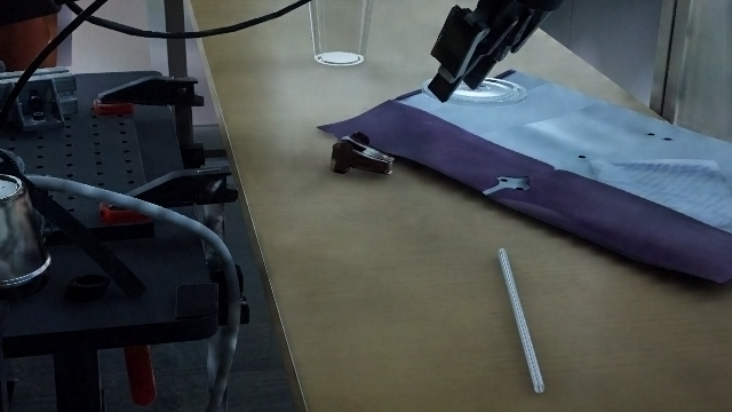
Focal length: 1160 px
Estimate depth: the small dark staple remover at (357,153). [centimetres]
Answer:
105.7 cm
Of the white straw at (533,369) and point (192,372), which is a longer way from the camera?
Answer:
point (192,372)
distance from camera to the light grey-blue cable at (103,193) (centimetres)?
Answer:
87.7 cm
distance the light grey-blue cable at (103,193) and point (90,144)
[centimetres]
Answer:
21.5 cm
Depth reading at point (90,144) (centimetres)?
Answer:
107.8 cm
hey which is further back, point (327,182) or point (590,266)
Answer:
point (327,182)
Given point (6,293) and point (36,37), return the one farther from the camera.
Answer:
point (36,37)
